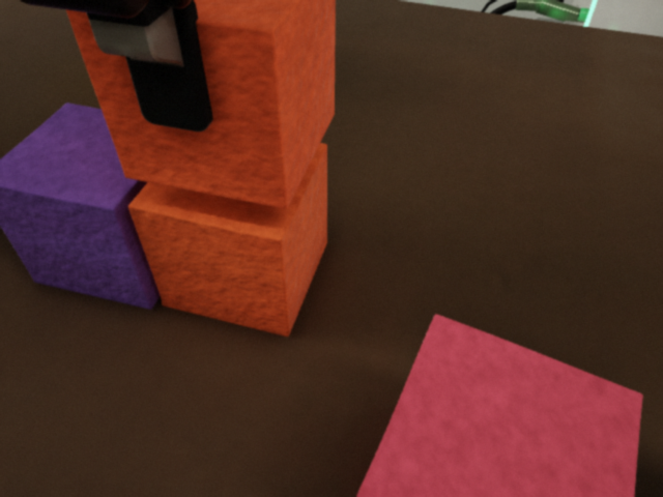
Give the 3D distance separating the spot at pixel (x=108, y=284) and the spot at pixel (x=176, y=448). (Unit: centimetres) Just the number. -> 8.1
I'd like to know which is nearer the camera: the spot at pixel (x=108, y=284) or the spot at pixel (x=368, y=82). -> spot at pixel (x=108, y=284)
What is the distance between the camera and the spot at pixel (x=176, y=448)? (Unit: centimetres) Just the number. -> 20.0
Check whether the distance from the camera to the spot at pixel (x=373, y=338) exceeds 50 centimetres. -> no
